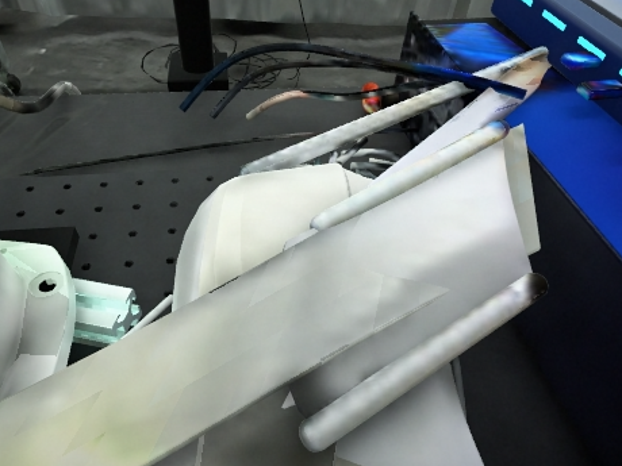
**Question:** how far apart point (69, 288) and point (135, 233)
Measure in m.
**Answer:** 0.079 metres

**Question:** how far apart point (537, 384) and point (154, 227)
Measure in m.
**Answer:** 0.249 metres

**Question:** how far apart point (525, 193) and point (108, 100)
Measure in m.
**Answer:** 0.368 metres

**Question:** Guess how far point (154, 227) is from the lens. Measure in m.
**Answer:** 0.299 metres

**Question:** point (537, 384) further than 0.33 metres from cam
**Answer:** no

**Question:** Along the viewing direction, how far away is point (135, 233)? Measure in m.
**Answer:** 0.296 metres

